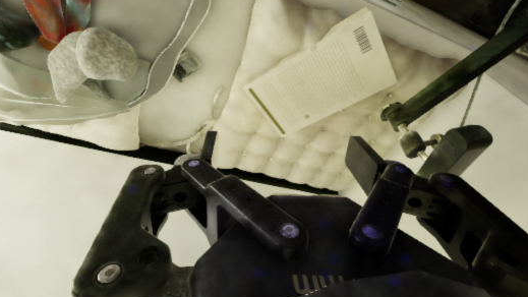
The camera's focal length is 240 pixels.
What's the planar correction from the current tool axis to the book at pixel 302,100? 7.4 centimeters to the right, then 5.3 centimeters down
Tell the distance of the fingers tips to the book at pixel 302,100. 27.7 centimeters
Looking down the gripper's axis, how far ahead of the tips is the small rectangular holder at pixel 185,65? 31.9 centimeters
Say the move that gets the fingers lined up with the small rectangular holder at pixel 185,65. 14.1 centimeters to the left, then 0.0 centimeters up
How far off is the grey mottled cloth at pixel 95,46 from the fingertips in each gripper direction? 22.0 centimeters to the left, then 4.8 centimeters up, then 17.9 centimeters forward
